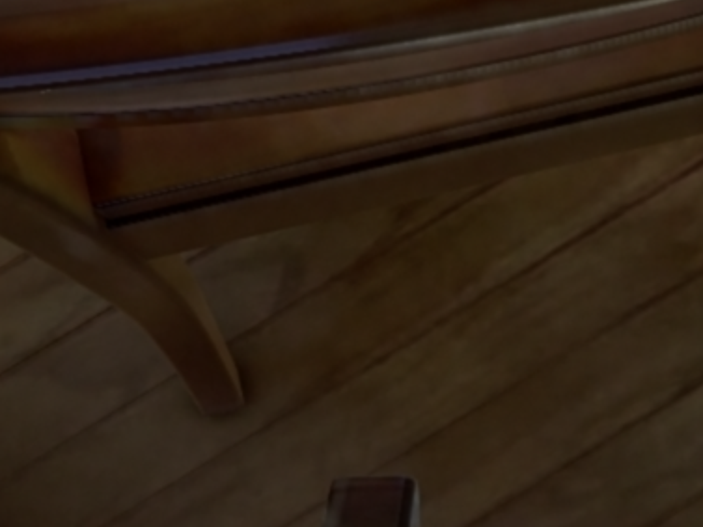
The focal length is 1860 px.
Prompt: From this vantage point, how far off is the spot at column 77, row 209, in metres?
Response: 0.681 metres

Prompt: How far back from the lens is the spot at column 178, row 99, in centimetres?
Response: 52.3 centimetres

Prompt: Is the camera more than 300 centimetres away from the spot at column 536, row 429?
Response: no

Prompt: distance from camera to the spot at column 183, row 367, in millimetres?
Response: 1043 millimetres

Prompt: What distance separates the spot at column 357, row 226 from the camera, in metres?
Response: 1.148 metres

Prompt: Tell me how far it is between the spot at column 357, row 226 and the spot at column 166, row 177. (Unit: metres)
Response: 0.448 metres

